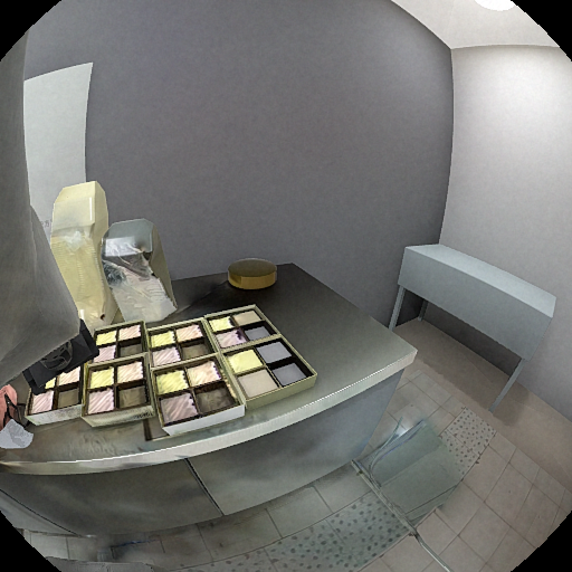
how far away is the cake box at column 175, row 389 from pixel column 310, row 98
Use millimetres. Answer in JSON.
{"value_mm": 1323}
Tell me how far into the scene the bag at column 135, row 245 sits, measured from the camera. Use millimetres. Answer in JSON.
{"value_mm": 638}
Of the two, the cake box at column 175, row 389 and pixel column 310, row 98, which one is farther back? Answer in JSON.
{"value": "pixel column 310, row 98"}
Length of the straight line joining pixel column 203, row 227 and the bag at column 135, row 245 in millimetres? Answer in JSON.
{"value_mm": 450}
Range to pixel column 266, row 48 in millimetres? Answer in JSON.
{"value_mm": 795}
